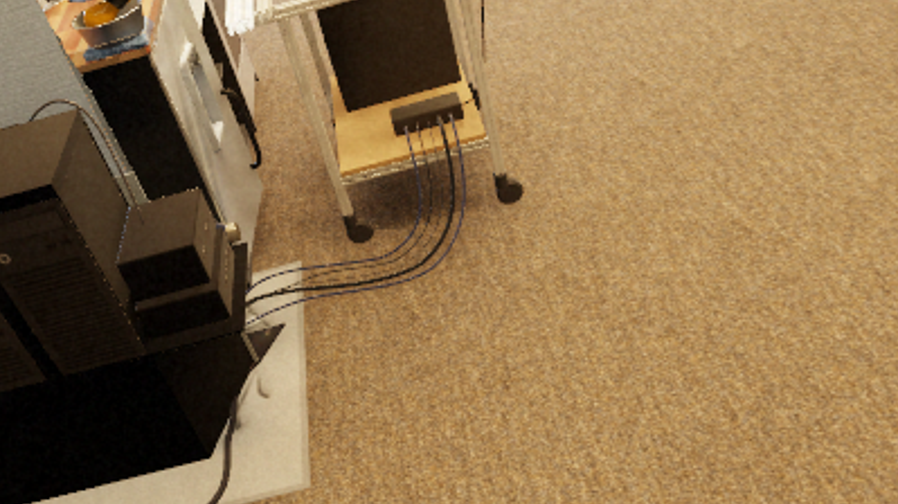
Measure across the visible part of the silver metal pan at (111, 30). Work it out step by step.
Real size ≈ 10.5 cm
Edges: (78, 31), (143, 13)
Size in the image = √((143 − 78)² + (31 − 13)²) = 67 px
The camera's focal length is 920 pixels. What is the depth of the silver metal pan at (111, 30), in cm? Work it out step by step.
Depth = focal length × real size / size in the image = 920 × 10.5 / 67 = 144.2 cm
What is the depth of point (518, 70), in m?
2.243
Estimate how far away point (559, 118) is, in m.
2.032
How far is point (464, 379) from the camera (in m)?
1.495
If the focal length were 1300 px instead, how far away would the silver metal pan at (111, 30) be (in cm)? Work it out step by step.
Depth = focal length × real size / size in the image = 1300 × 10.5 / 67 = 203.7 cm
